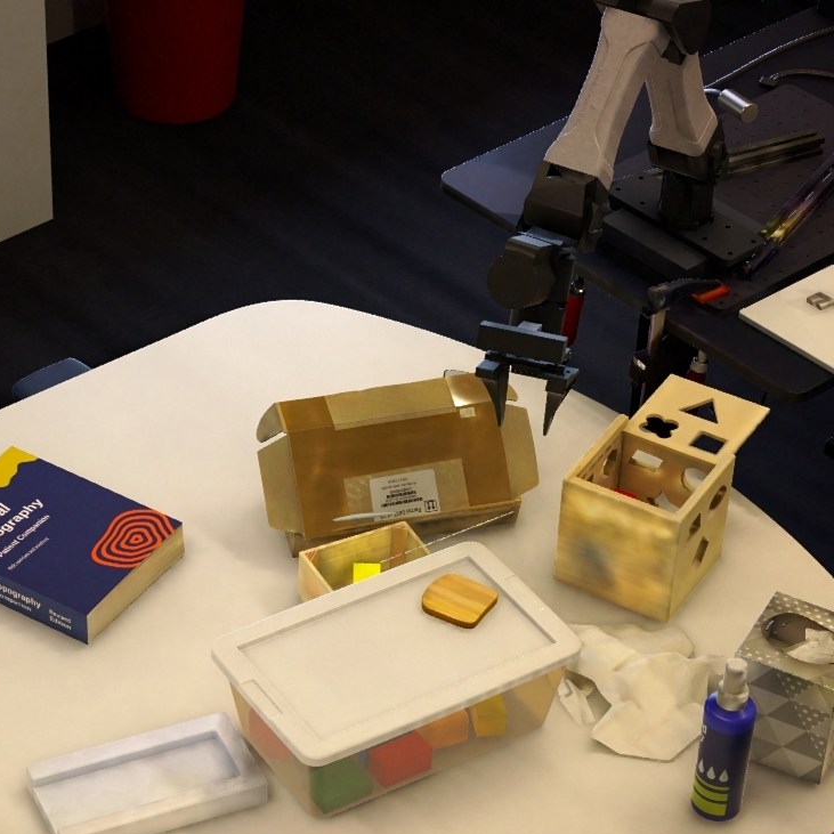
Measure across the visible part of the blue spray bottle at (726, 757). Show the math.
Real span ≈ 5.0 cm
Edges: (697, 753), (748, 761)
Apparent span = √((748 - 697)² + (761 - 753)²) = 52 px
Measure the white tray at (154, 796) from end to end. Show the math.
Real span ≈ 22.1 cm
Edges: (41, 814), (250, 754)
Apparent span = √((250 - 41)² + (814 - 754)²) = 217 px
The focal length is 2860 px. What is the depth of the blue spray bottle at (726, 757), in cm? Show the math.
Distance = focal length × real span / apparent span = 2860 × 5.0 / 52 = 275.0 cm
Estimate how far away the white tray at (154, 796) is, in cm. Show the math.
Distance = focal length × real span / apparent span = 2860 × 22.1 / 217 = 291.3 cm
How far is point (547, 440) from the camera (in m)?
3.365
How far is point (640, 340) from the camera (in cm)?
350.8
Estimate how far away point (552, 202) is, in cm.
299.0
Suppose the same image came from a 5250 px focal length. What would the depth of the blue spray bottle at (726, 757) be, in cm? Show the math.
Distance = focal length × real span / apparent span = 5250 × 5.0 / 52 = 504.8 cm
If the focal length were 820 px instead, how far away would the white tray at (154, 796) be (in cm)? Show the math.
Distance = focal length × real span / apparent span = 820 × 22.1 / 217 = 83.5 cm
